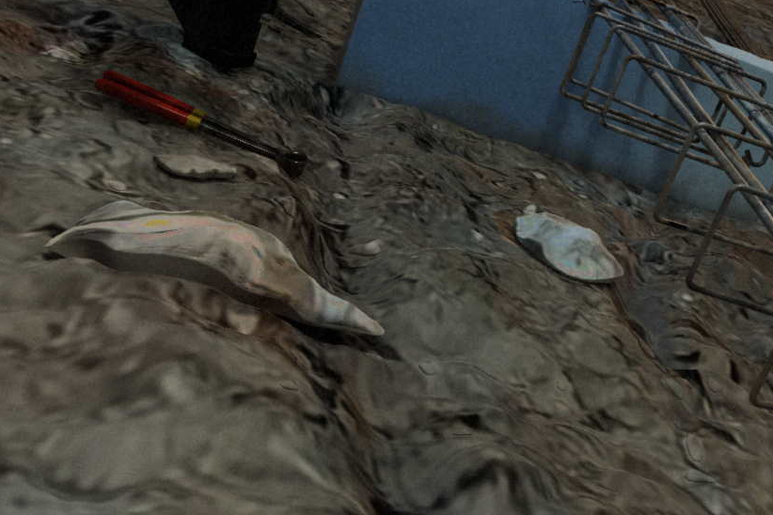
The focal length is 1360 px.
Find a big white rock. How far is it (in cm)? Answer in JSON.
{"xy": [547, 236], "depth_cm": 141.6}
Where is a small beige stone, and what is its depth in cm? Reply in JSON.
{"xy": [200, 166], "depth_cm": 124.4}
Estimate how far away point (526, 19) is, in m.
1.72
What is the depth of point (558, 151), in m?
1.80
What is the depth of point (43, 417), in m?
0.84
